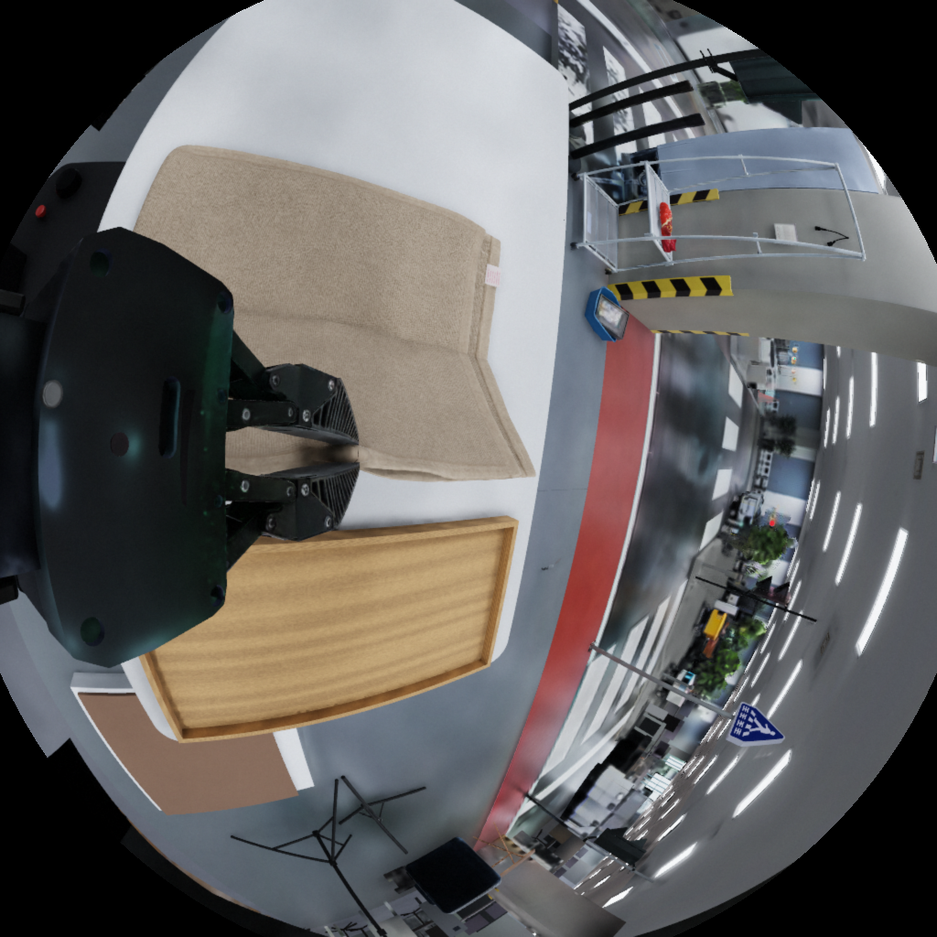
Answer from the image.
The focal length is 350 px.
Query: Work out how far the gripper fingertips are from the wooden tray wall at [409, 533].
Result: 192 mm.
